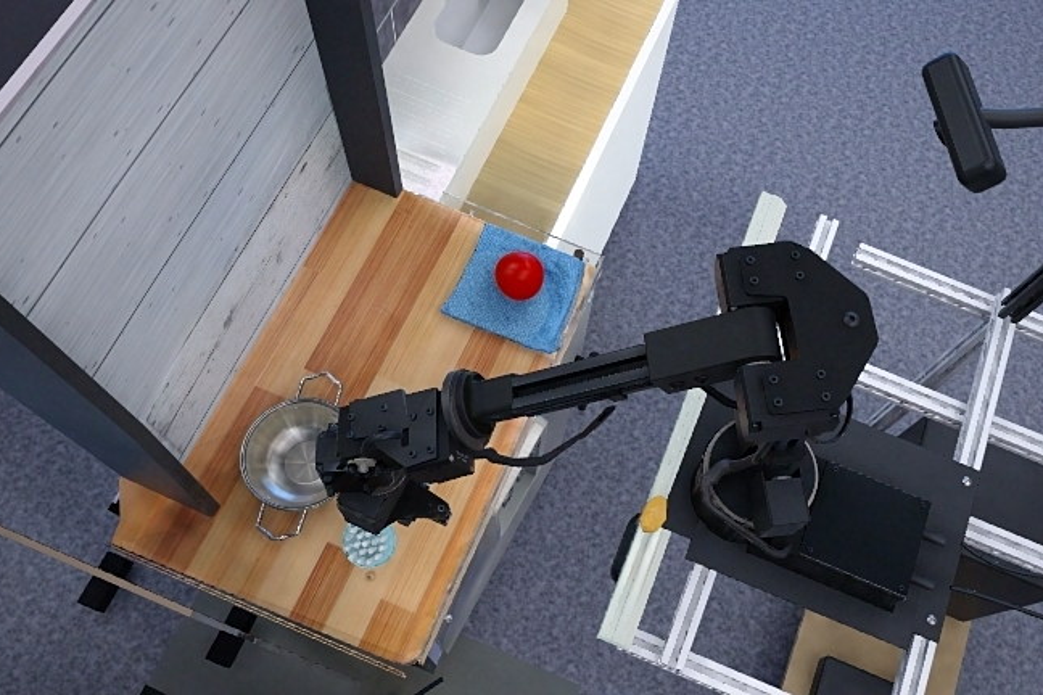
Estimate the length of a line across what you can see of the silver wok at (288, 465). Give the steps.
Real size ≈ 11.7 cm
Edge pixels: (285, 538), (292, 399)
Size in the image = sqrt((292 - 285)^2 + (538 - 399)^2) = 139 px
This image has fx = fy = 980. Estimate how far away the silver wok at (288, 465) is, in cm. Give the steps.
Depth = focal length * real size / size in the image = 980 * 11.7 / 139 = 82.5 cm
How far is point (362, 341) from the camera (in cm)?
88.1
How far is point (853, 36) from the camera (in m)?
1.845
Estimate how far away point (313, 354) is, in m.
0.872
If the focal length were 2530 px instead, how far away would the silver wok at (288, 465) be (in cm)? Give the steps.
Depth = focal length * real size / size in the image = 2530 * 11.7 / 139 = 213.0 cm
